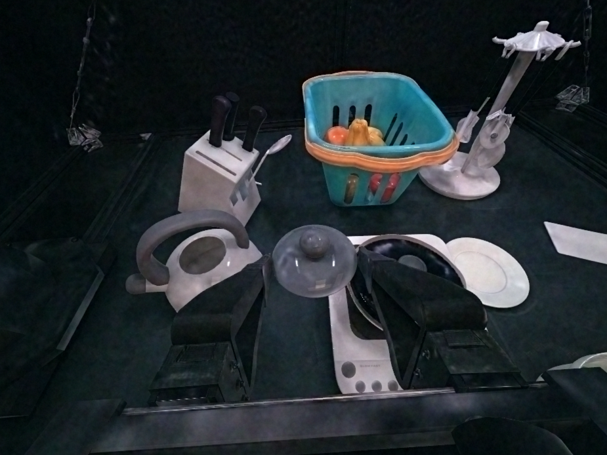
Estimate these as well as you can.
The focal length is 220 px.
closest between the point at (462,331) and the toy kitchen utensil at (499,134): the point at (462,331)
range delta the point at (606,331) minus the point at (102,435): 17.8 centimeters
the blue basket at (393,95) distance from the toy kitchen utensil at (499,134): 18.2 centimeters
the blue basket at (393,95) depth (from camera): 40.1 centimeters
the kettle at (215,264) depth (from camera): 30.8 centimeters
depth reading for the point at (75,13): 38.7 centimeters
